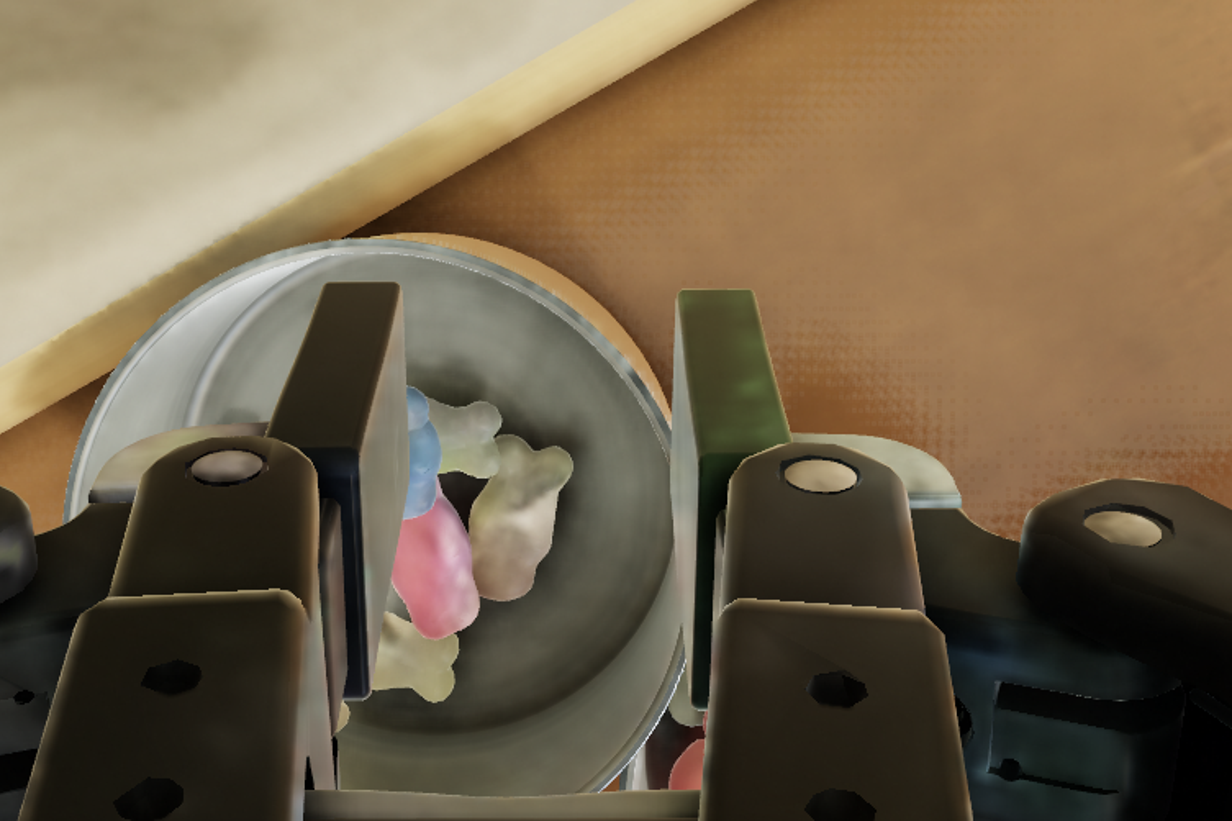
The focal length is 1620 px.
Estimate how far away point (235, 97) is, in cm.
16.6
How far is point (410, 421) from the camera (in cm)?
23.1
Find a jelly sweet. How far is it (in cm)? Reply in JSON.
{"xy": [510, 528], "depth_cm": 23.9}
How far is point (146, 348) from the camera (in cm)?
21.0
